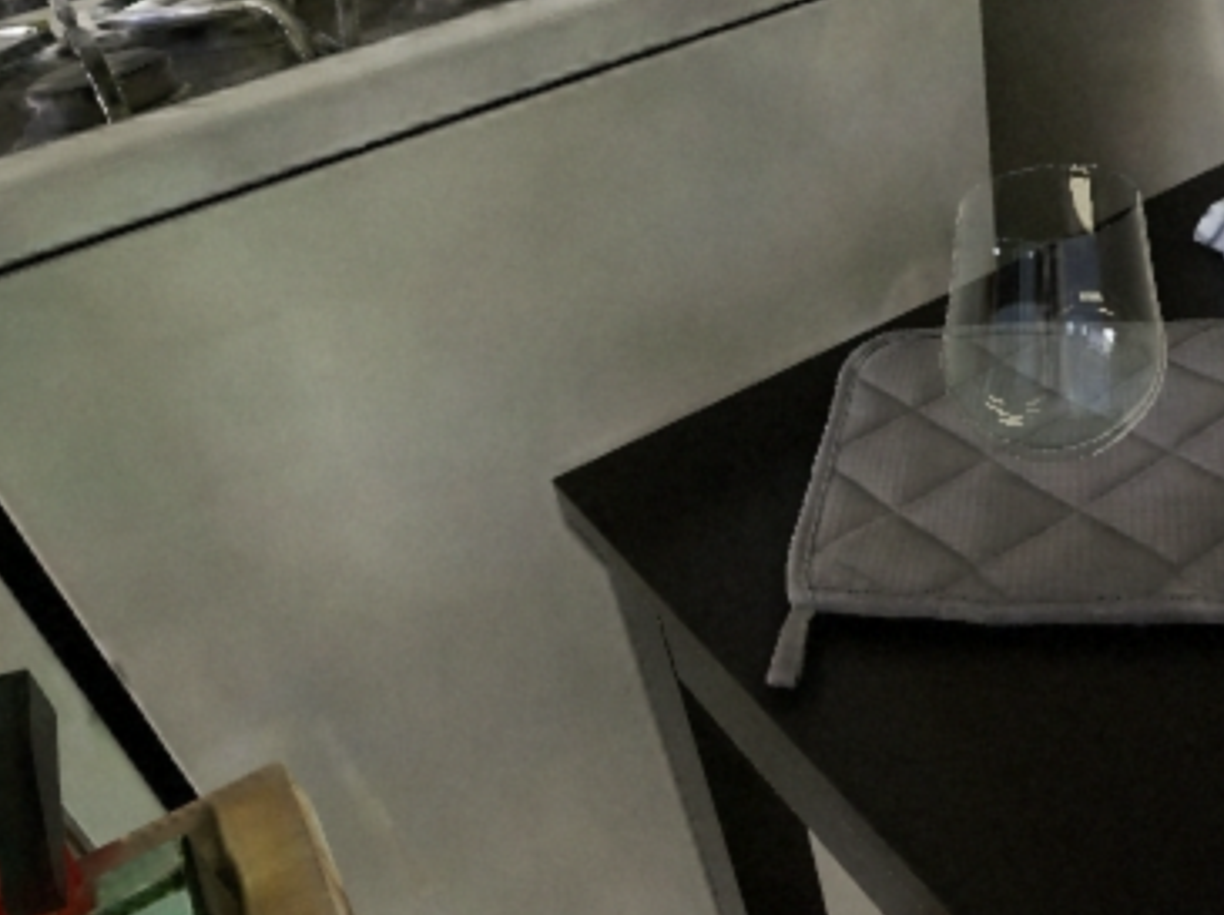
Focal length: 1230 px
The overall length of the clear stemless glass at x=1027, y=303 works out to 121 mm.
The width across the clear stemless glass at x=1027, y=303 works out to 80 mm.
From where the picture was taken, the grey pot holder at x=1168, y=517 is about 477 mm away.
